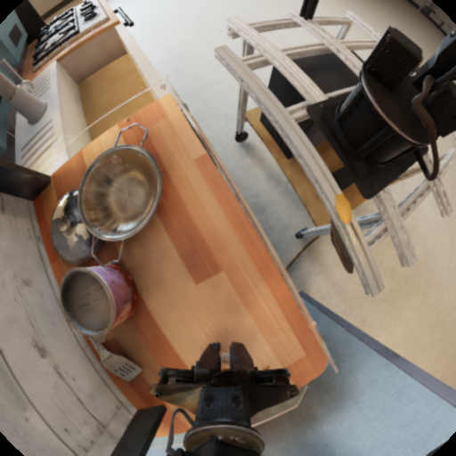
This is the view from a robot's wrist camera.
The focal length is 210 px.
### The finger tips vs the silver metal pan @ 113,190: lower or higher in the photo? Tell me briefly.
The finger tips are lower in the photo.

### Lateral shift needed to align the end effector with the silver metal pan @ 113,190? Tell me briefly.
12.5 cm to the left.

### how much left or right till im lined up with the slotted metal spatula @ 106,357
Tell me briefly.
Should be 13.1 cm to the left.

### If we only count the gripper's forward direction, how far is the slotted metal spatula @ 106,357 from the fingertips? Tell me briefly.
The slotted metal spatula @ 106,357: 0.6 cm.

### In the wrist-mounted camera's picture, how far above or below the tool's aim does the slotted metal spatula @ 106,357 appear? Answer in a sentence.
Moving 2.7 cm down aligns it.

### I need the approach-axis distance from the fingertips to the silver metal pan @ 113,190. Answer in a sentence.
That'd be 2.5 cm.

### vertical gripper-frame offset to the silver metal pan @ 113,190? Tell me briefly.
Target offset 16.0 cm up.

